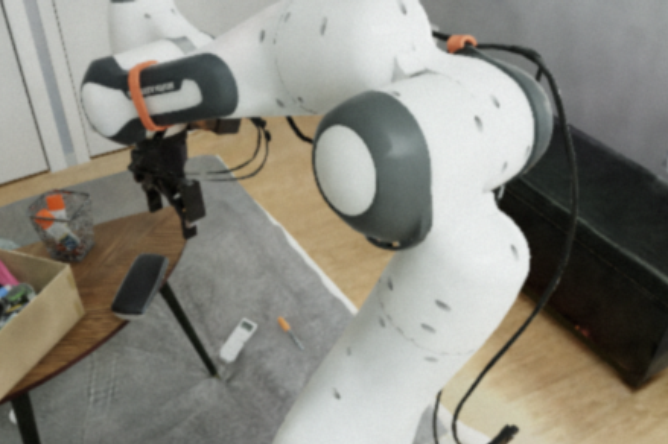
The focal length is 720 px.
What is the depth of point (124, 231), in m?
1.433
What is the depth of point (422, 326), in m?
0.605
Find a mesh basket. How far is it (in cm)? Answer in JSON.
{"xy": [82, 254], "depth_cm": 136.3}
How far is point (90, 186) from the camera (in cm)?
235.5
